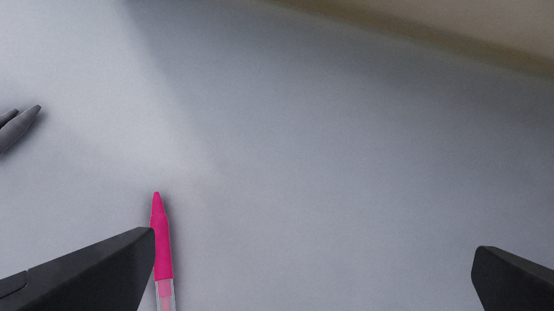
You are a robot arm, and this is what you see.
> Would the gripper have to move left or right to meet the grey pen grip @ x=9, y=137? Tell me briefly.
Left, that's it.
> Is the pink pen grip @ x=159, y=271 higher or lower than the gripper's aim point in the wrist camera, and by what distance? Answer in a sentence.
Shift 0.078 m down to line up.
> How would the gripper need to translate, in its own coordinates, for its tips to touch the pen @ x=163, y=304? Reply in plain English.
Estimate: 0.080 m to the left, 0.094 m down and 0.105 m forward.
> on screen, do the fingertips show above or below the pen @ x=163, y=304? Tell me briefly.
The fingertips appear above the pen @ x=163, y=304 in the photo.
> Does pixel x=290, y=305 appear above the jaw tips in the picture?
No.
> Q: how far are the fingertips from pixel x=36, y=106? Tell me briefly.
0.262 m from the fingertips.
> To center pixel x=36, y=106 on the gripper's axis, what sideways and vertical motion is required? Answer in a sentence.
The in-plane displacement from the gripper axis to pixel x=36, y=106 amounts to 0.188 m to the left and 0.014 m up.
